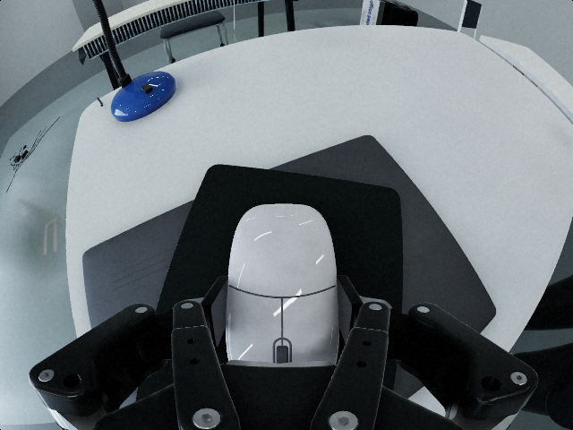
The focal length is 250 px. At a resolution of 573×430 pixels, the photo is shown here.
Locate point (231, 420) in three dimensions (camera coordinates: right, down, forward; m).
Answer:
(-0.010, 0.038, 0.033)

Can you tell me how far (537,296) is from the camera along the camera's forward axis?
0.154 m

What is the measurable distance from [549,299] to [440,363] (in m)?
0.599

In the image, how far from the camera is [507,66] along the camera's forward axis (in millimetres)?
465

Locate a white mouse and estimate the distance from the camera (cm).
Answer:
(269, 272), 11.9 cm

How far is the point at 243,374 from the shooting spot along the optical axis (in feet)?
0.177

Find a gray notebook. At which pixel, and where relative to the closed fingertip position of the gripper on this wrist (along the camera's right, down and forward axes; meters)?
(427,255), offset (0.110, -0.011, 0.031)

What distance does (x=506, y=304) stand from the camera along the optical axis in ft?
0.512

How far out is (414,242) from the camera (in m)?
0.172

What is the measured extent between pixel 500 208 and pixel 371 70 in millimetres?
276

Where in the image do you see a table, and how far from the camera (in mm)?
(507, 52), 596 mm

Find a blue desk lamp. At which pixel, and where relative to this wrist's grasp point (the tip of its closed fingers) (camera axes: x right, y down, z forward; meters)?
(138, 91), offset (-0.200, -0.210, 0.130)

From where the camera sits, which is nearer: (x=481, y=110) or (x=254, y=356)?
(x=254, y=356)

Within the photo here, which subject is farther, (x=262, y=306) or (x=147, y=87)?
(x=147, y=87)

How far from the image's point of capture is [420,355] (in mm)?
75

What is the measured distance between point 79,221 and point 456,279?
1.189ft

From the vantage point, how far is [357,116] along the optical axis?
267mm

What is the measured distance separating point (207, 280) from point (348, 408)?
138mm

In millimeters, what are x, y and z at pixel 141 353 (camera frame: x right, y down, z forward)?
(-58, 55, 76)

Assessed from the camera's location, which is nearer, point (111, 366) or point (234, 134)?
point (111, 366)

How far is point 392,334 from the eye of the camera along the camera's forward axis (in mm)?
78
